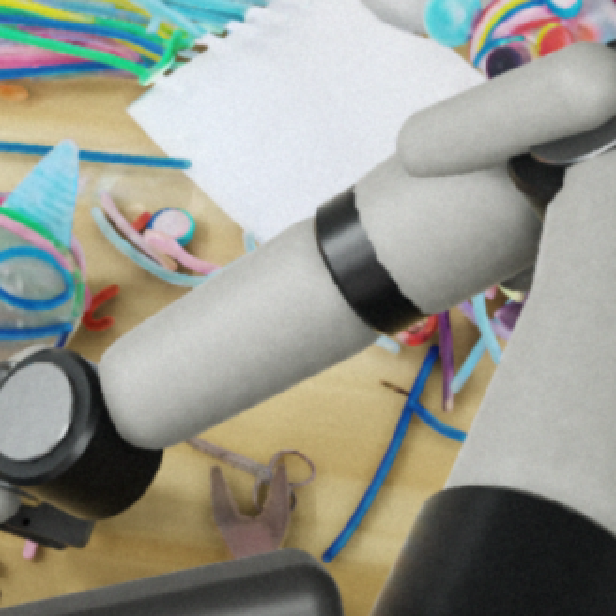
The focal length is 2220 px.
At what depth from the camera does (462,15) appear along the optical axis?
4.469 feet

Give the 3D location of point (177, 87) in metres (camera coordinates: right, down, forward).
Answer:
(-0.080, -0.136, 1.371)

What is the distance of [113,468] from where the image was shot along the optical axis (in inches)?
37.98

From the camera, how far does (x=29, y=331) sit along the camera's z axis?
1223 mm

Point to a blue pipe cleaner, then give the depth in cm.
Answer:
[359, 511], 123.8 cm

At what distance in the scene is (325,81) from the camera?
1.394 m

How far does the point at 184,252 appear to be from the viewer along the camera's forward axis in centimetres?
133.4

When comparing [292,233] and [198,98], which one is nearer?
[292,233]

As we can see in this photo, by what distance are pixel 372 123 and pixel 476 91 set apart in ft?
1.647

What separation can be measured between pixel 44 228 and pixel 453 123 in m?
0.415

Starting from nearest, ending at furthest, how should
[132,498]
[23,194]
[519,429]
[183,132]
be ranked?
1. [519,429]
2. [132,498]
3. [23,194]
4. [183,132]

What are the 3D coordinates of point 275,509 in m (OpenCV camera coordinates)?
(-0.018, 0.112, 1.229)

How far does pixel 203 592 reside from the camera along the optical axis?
0.656 metres

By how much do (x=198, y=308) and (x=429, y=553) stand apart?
25.1cm

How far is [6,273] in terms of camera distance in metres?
1.217

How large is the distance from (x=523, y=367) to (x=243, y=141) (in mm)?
630

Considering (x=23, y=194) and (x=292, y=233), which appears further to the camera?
(x=23, y=194)

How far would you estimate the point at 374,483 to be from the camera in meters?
1.249
